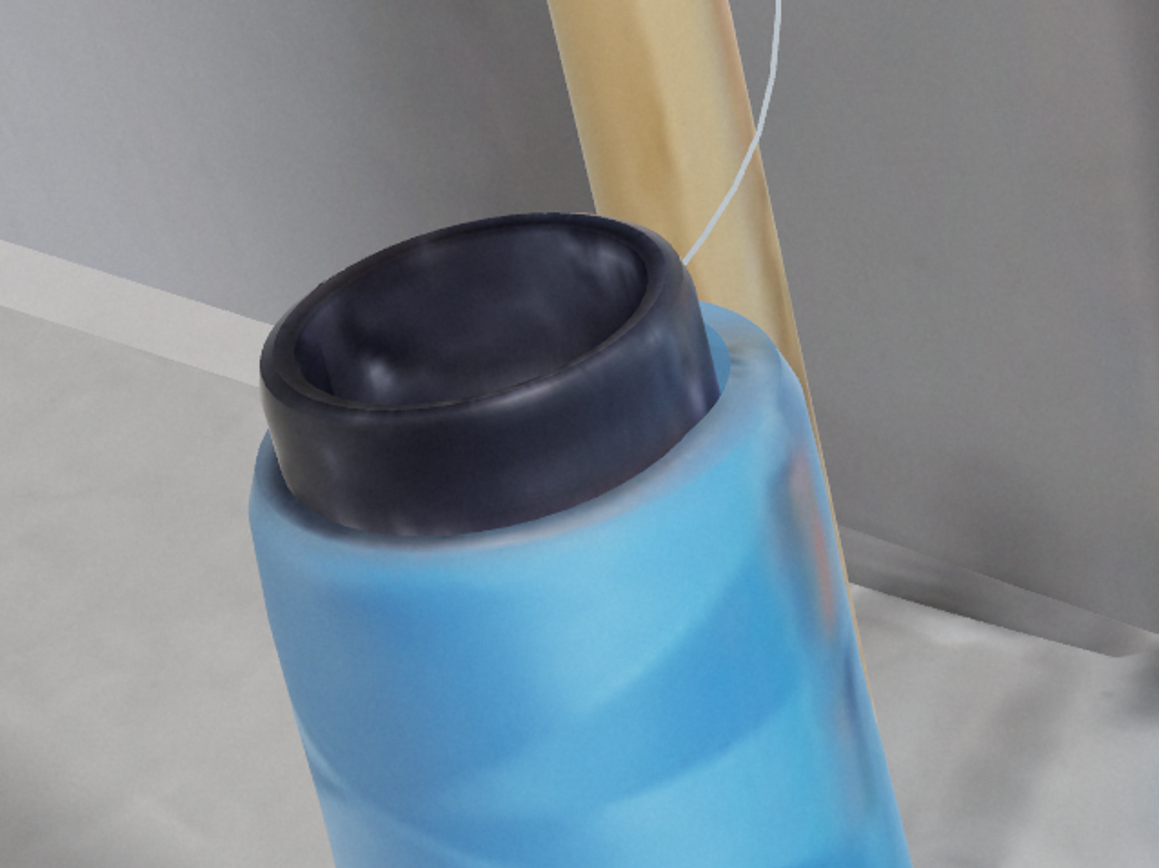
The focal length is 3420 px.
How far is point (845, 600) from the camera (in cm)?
27.1
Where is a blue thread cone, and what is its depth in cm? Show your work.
Position in the image: (669, 696)
Edge pixels: (316, 789), (860, 660)
Apparent size = √((860 − 316)² + (789 − 660)²) = 559 px
Physical size ≈ 4.4 cm
Depth = focal length × physical size ÷ apparent size = 3420 × 4.4 ÷ 559 = 26.9 cm
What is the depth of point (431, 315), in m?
0.271
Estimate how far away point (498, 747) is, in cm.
25.3
